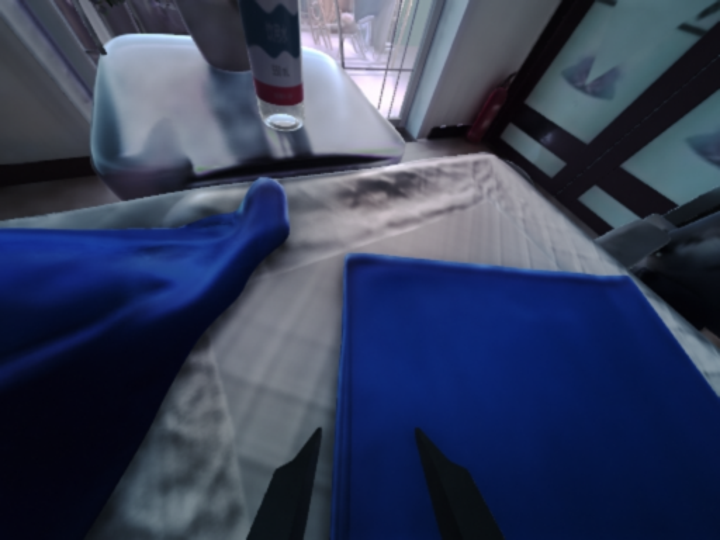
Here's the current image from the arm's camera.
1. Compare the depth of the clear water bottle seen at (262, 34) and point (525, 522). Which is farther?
clear water bottle seen at (262, 34)
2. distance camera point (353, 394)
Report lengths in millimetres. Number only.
143
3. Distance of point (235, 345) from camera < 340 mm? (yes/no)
Yes.
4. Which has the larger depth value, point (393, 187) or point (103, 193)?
point (103, 193)
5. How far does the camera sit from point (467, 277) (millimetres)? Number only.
210
